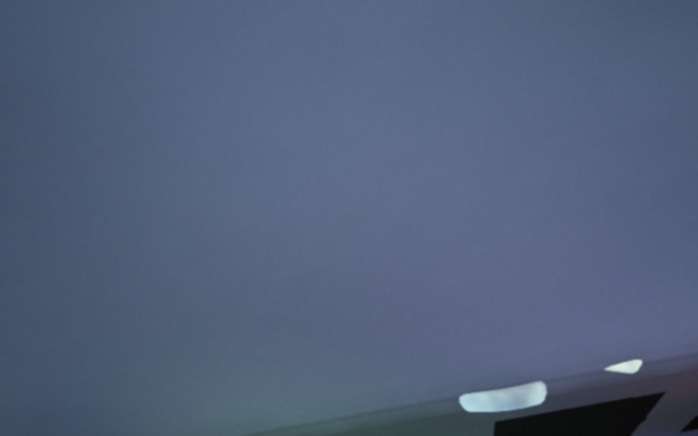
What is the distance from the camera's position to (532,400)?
39.0 centimetres

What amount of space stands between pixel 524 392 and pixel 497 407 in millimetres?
17

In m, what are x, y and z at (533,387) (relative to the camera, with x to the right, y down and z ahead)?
(0.104, 0.095, 0.392)

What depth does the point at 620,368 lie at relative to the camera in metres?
0.389

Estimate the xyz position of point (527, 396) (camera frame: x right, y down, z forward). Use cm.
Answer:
(9.9, 9.9, 39.1)

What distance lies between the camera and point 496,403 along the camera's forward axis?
39.3cm

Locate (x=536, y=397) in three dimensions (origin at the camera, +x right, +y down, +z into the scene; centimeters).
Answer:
(10.4, 10.0, 38.9)

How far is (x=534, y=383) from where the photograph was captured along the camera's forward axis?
0.394 metres

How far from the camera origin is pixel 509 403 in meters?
0.392

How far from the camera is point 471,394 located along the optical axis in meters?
0.397

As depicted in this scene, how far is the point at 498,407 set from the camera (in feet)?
1.289

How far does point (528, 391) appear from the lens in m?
0.392

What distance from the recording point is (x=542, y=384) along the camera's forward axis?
393 millimetres
